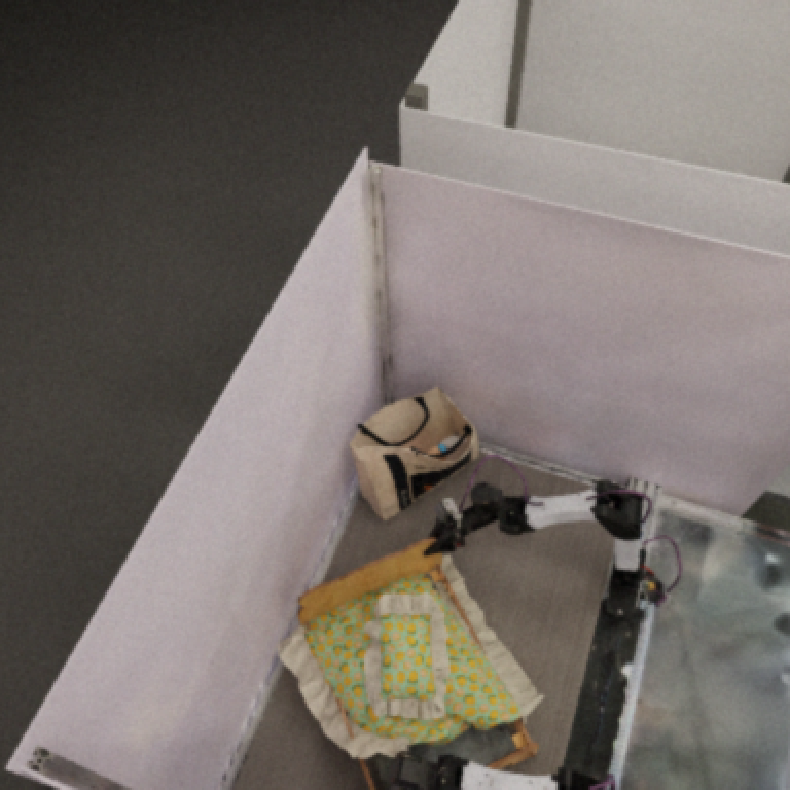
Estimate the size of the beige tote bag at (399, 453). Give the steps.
Physical span ≈ 34.8 cm
Opposite edges: (358, 483), (460, 411)
Apparent span = sqrt((460 - 358)^2 + (483 - 411)^2) = 125 px
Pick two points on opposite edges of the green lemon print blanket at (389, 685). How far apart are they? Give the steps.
Physical span ≈ 47.3 cm
Opposite edges: (318, 722), (495, 633)
Apparent span = sqrt((495 - 318)^2 + (722 - 633)^2) = 198 px
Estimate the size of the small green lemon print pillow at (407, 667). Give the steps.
Physical span ≈ 27.0 cm
Opposite edges: (407, 595), (407, 717)
Apparent span = 717 - 595 = 122 px
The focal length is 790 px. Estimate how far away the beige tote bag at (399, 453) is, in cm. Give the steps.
Distance = focal length * physical span / apparent span = 790 * 34.8 / 125 = 219.9 cm
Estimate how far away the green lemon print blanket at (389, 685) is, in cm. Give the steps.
Distance = focal length * physical span / apparent span = 790 * 47.3 / 198 = 188.7 cm
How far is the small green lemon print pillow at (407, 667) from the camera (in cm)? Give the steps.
Distance = focal length * physical span / apparent span = 790 * 27.0 / 122 = 174.8 cm
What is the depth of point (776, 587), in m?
2.054
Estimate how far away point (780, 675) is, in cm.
193.3
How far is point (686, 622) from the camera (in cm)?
201.6
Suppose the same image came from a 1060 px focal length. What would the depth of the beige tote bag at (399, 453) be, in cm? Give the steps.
Distance = focal length * physical span / apparent span = 1060 * 34.8 / 125 = 295.1 cm
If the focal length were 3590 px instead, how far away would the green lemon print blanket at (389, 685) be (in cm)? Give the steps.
Distance = focal length * physical span / apparent span = 3590 * 47.3 / 198 = 857.6 cm
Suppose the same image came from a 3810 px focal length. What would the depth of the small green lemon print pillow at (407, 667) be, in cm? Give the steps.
Distance = focal length * physical span / apparent span = 3810 * 27.0 / 122 = 843.2 cm
